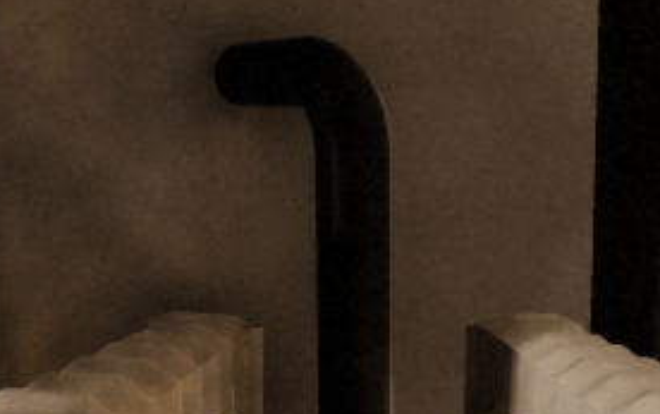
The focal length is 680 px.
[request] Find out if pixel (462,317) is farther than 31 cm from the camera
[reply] No.
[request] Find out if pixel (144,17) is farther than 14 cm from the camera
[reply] No.
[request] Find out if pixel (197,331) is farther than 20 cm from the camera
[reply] No.
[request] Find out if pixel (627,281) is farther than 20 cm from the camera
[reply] Yes.
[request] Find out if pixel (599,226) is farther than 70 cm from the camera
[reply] No.
